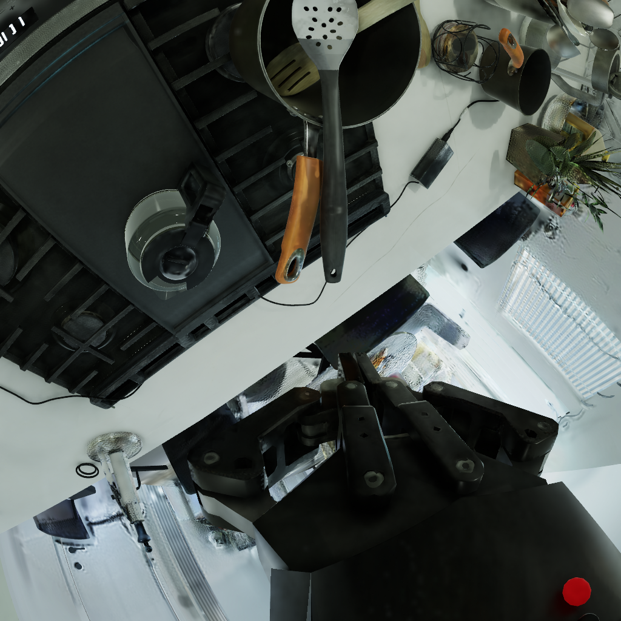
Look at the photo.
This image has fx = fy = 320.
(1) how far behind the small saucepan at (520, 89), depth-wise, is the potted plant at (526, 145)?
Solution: Depth difference is 9 cm.
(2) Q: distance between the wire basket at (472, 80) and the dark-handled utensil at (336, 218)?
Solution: approx 42 cm
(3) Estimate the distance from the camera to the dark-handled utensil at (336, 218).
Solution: Its depth is about 31 cm.
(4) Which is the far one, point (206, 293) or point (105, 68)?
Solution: Point (206, 293), it's more distant.
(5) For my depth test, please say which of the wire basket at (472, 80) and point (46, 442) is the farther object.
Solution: Point (46, 442) is deeper.
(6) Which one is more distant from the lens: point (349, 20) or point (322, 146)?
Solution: point (322, 146)
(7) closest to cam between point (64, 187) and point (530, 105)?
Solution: Closer: point (64, 187)
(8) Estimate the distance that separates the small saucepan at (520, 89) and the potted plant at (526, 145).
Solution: Around 15 cm, point to point.
